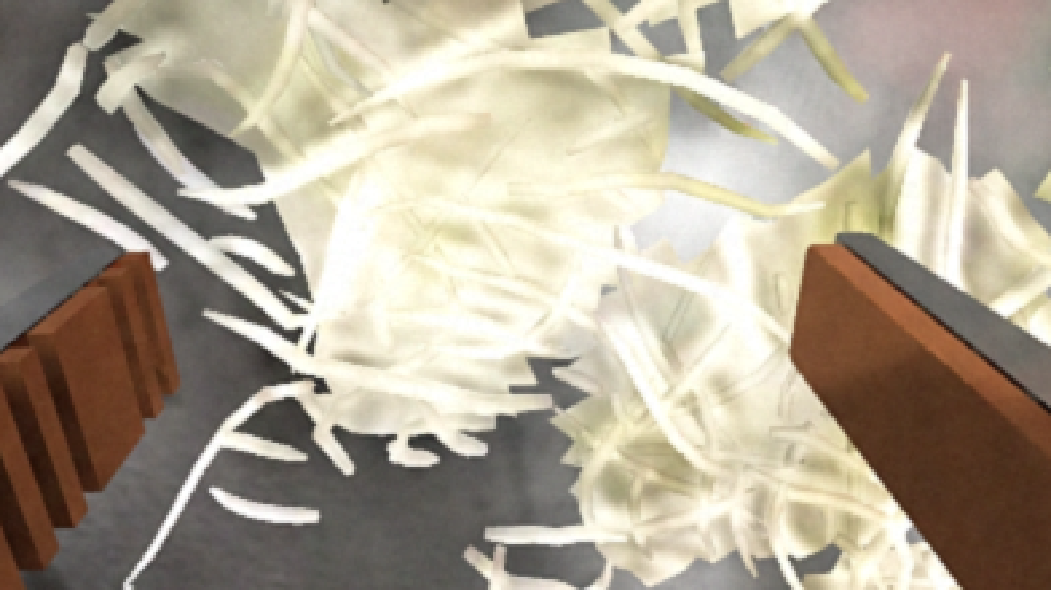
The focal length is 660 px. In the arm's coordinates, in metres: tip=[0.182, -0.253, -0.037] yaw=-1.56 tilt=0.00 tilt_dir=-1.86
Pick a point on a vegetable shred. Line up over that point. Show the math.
Vegetable shred: pixel (124, 234)
Where the gripper would land: (485, 188)
Error right in the image ≈ -0.062 m
Error up in the image ≈ -0.007 m
Image right, in the arm's axes = (cos(yaw), sin(yaw)) = (cos(-1.56), sin(-1.56)) = (0.011, -1.000)
Image up, in the arm's axes = (-sin(yaw), cos(yaw)) = (1.000, 0.011)
Move = error right × image right + error up × image up = -0.062 × (0.011, -1.000) + (-0.007) × (1.000, 0.011) = (-0.008, 0.062) m
New position = tip + move = (0.182, -0.253) + (-0.008, 0.062) = (0.174, -0.191) m
Length of the move = √((-0.008)² + 0.062²) = 0.063 m
Lined up before the move (within 0.02 m)? 0.063 ≥ 0.02, so no
